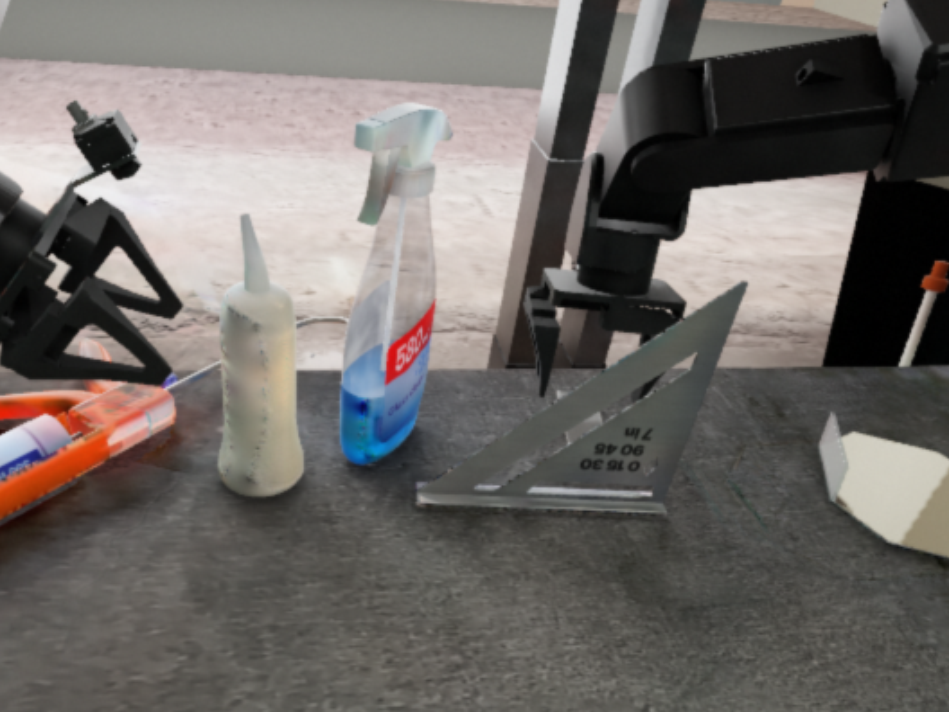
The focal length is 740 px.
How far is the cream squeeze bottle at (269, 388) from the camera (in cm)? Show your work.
Actual span ≈ 4.9 cm
Edge pixels: (222, 388), (296, 388)
Apparent span = 296 − 222 = 74 px
Distance from the camera = focal length × actual span / apparent span = 740 × 4.9 / 74 = 49.0 cm
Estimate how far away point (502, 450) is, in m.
0.529
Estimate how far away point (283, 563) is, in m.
0.491
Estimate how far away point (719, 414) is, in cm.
67.3
